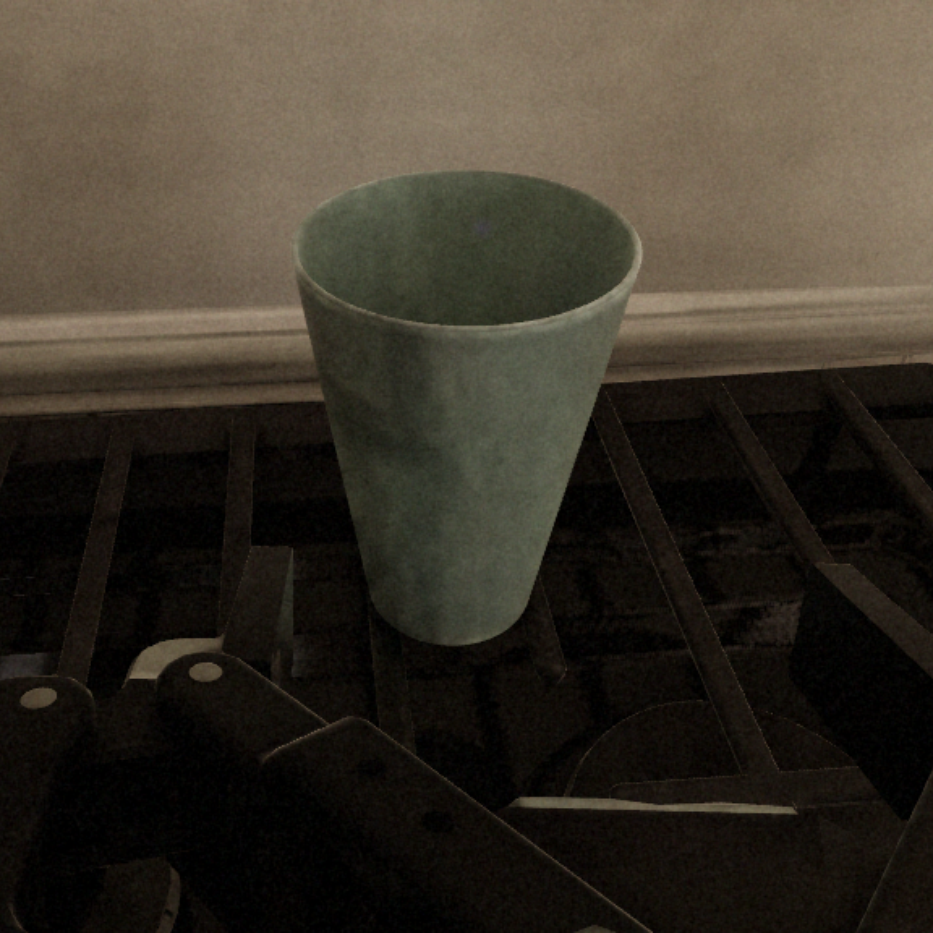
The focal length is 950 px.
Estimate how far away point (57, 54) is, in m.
0.397
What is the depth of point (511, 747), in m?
0.346
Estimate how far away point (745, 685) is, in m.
0.364
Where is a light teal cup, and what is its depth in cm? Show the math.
Position in the image: (447, 281)
Opposite edges: (362, 561), (493, 170)
Size in the image = sqrt((493 - 362)^2 + (561 - 170)^2) = 412 px
Physical size: about 12.3 cm
Depth = focal length * physical size / size in the image = 950 * 12.3 / 412 = 28.4 cm
